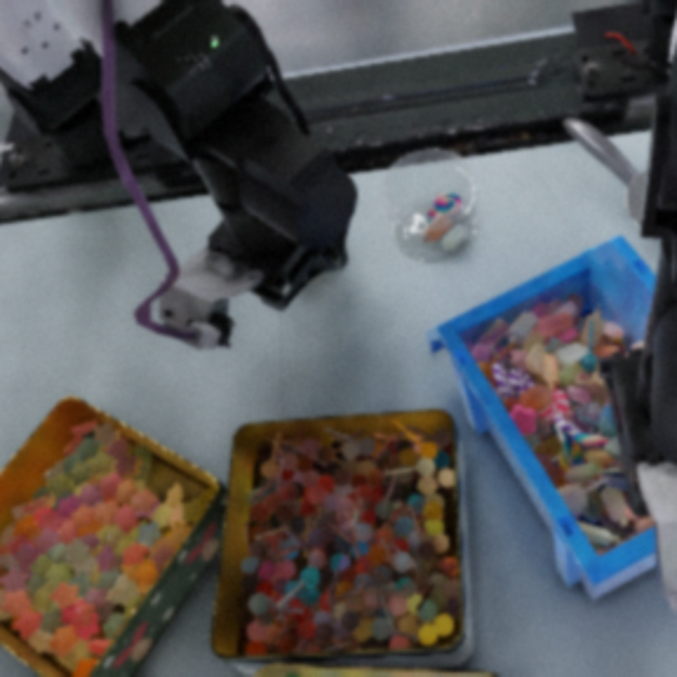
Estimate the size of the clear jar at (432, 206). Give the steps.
True span: about 10.3 cm
Endpoints: (421, 150), (443, 263)
Span in pixels = sqrt((443 - 421)^2 + (263 - 150)^2) = 115 px
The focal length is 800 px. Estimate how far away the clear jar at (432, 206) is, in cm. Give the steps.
Distance = focal length * true span / span in pixels = 800 * 10.3 / 115 = 71.7 cm
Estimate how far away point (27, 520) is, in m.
0.631
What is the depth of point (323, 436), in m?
0.630
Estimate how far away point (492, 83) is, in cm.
83.3
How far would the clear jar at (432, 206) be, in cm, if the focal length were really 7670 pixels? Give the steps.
Distance = focal length * true span / span in pixels = 7670 * 10.3 / 115 = 687.0 cm
